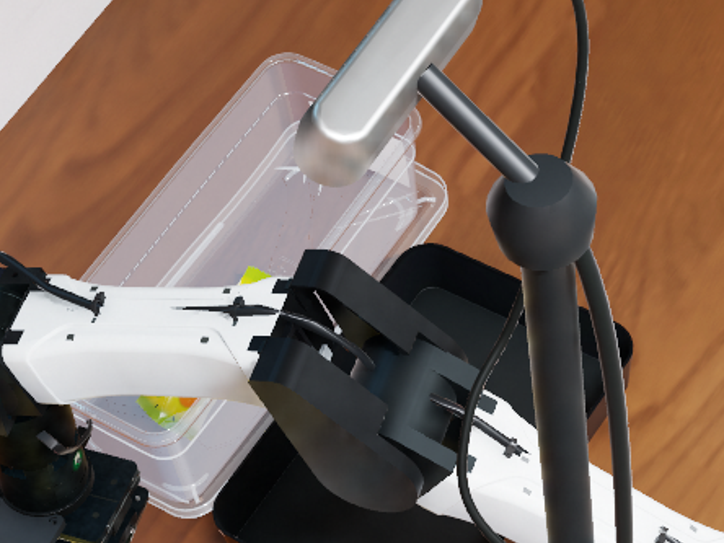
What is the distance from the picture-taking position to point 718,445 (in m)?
1.83

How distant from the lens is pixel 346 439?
147.2 cm

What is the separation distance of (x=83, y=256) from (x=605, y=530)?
59.9 cm

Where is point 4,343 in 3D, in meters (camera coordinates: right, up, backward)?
(-0.205, -0.041, -1.565)

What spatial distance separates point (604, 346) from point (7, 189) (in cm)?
117.8

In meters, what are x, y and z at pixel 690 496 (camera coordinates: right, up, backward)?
(0.218, -0.149, -1.807)

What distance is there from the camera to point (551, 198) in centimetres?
86.0

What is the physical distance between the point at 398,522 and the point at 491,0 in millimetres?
470

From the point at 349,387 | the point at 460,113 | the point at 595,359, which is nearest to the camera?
the point at 460,113

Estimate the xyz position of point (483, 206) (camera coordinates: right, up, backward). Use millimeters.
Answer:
(88, 47, -1975)

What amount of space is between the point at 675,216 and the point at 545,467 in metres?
0.97

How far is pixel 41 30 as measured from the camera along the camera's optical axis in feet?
6.81

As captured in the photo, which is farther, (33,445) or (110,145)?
(110,145)

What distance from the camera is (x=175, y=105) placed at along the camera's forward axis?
2071 mm

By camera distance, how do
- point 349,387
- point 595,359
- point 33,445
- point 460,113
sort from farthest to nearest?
1. point 595,359
2. point 33,445
3. point 349,387
4. point 460,113

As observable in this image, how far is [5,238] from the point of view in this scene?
6.610 ft

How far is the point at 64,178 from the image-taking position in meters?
2.04

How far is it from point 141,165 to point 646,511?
631 mm

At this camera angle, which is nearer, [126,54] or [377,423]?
[377,423]

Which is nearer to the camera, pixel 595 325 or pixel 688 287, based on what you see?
pixel 595 325

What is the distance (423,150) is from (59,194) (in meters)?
0.27

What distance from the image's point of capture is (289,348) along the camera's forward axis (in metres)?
1.46

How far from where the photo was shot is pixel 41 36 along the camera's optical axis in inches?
81.84
